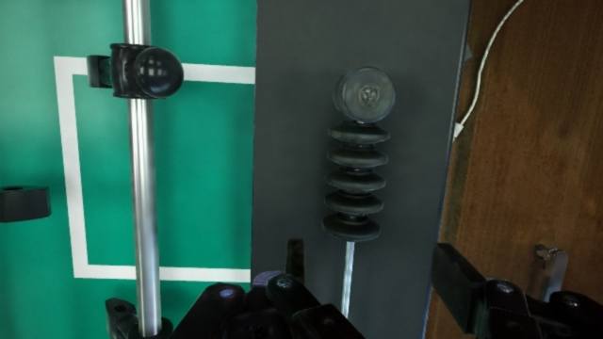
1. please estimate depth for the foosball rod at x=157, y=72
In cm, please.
20.3 cm.
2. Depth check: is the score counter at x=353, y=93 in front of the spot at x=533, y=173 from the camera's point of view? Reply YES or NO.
YES
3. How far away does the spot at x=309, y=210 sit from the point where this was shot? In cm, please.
Maybe 21.1 cm.
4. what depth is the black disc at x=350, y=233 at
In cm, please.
It's about 17.9 cm away.
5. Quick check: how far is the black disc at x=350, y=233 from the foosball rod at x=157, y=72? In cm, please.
14.2 cm or so.
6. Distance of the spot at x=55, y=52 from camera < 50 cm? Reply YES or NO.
YES
